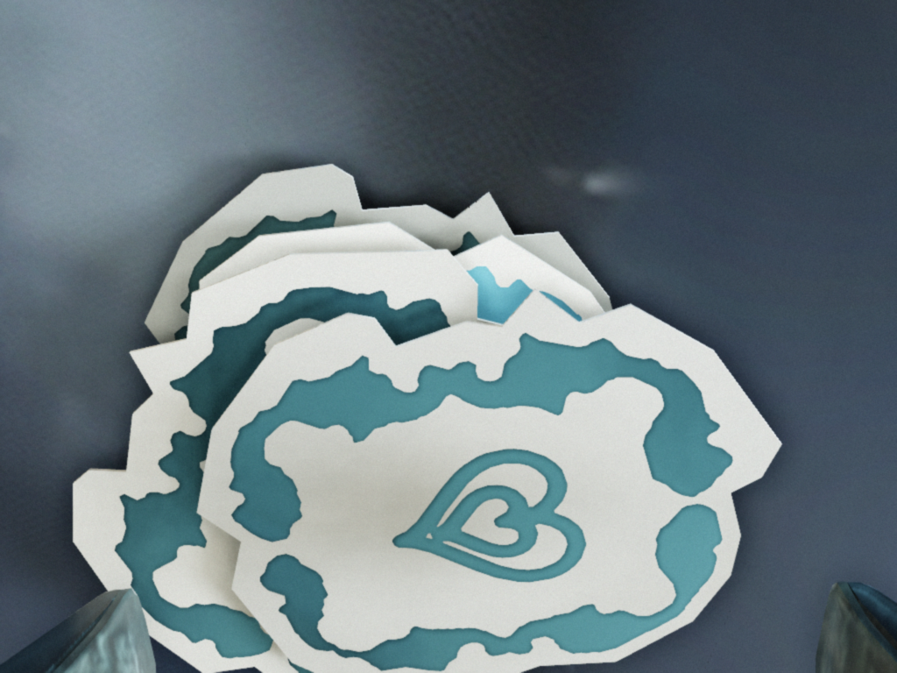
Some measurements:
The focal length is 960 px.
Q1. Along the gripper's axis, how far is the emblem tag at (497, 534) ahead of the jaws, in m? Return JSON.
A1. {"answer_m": 0.014}

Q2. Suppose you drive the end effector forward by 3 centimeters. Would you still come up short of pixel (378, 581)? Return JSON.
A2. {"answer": false}

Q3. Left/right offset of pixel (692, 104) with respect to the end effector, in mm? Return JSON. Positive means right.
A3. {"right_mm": 21}

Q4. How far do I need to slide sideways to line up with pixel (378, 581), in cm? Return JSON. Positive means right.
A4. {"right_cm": -1.1}

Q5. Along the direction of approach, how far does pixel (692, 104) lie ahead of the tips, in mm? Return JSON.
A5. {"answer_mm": 23}

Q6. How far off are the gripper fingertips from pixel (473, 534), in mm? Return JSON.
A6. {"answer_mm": 15}

